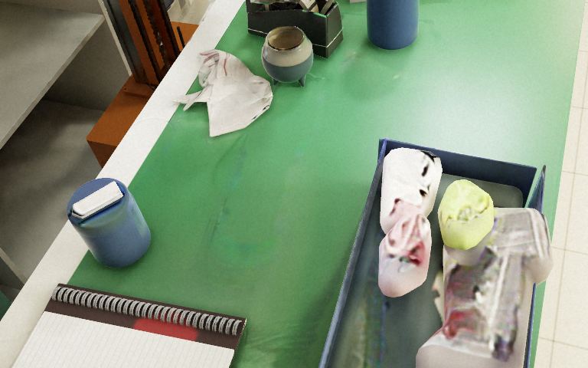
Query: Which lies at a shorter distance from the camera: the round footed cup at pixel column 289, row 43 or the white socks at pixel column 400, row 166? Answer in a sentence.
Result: The white socks are closer to the camera.
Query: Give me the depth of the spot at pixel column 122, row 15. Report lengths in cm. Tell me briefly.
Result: Looks like 186.1 centimetres.
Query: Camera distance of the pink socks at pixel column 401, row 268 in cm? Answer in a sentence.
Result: That's 67.6 centimetres.
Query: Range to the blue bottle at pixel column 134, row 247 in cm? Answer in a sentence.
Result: It's roughly 85.3 centimetres from the lens.
